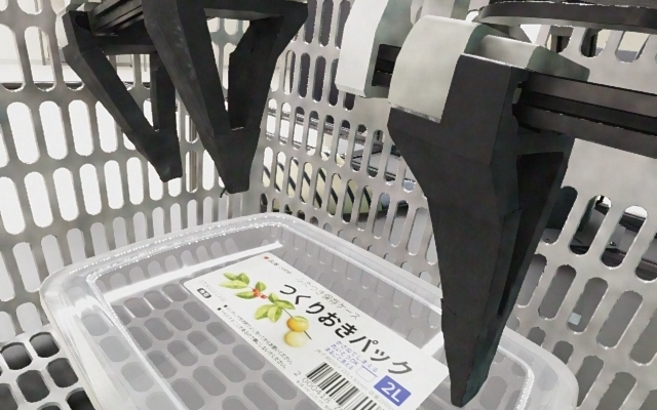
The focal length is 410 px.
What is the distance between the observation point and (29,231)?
0.259 m

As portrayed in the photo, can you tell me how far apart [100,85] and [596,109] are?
0.222m

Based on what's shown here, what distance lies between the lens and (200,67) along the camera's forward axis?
0.155 m

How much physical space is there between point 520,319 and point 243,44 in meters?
0.216

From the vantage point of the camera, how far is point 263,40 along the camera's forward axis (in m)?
0.177

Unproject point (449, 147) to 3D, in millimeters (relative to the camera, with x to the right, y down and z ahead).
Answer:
(24, -12, 83)

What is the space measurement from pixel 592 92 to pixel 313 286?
0.156m

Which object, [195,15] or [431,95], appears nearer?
[431,95]

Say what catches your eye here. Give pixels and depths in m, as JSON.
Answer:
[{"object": "grey shopping basket", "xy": [46, 12], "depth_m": 0.239}]

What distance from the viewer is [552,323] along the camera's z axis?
0.236m

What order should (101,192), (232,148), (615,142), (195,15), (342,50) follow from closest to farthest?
(615,142), (342,50), (195,15), (232,148), (101,192)

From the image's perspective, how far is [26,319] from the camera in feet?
0.923

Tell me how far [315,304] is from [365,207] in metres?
0.321

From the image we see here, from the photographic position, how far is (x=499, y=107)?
7.5 cm

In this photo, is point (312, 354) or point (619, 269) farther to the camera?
point (619, 269)

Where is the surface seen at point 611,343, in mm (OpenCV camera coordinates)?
(233, 114, 340)

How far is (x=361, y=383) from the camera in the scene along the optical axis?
15.3cm

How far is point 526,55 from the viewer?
0.254ft
